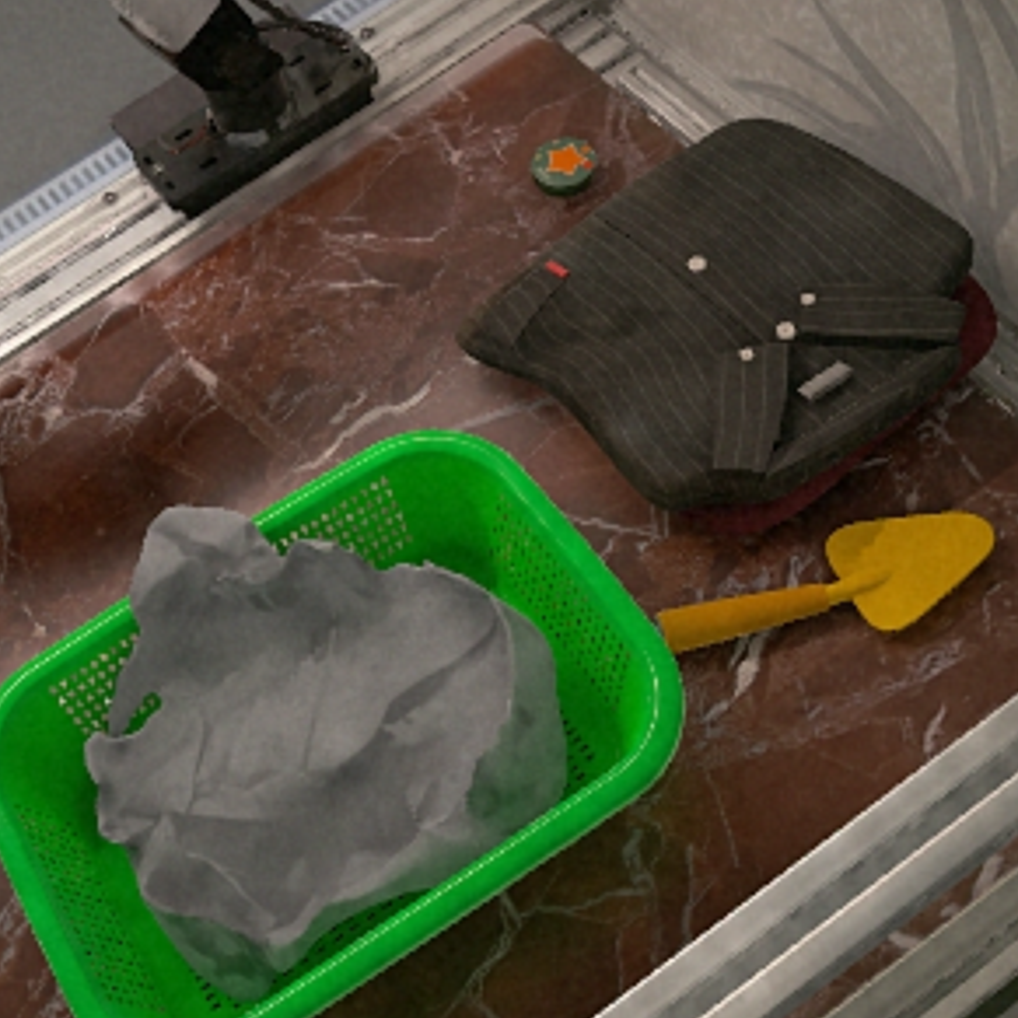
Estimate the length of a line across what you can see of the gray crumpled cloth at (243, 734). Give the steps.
True size ≈ 27.0 cm
Edges: (97, 828), (478, 585)
Size in the image = sqrt((478 - 97)^2 + (828 - 585)^2) = 452 px
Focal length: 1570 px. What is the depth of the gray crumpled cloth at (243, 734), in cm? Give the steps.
Depth = focal length * true size / size in the image = 1570 * 27.0 / 452 = 93.8 cm
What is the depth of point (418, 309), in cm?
114.6
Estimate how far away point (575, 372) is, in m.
1.028
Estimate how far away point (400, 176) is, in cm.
121.7
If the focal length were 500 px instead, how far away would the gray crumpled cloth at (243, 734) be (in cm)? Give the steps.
Depth = focal length * true size / size in the image = 500 * 27.0 / 452 = 29.9 cm
